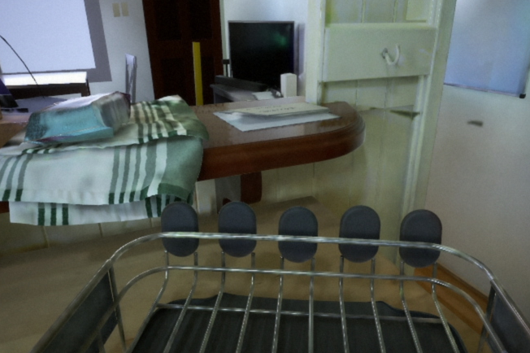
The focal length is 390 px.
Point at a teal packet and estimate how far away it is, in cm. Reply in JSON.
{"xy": [42, 132], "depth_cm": 46.1}
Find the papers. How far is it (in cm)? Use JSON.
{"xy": [238, 117], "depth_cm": 64.0}
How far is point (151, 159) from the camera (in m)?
0.468
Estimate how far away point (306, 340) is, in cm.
36.9
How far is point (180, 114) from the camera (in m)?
0.633
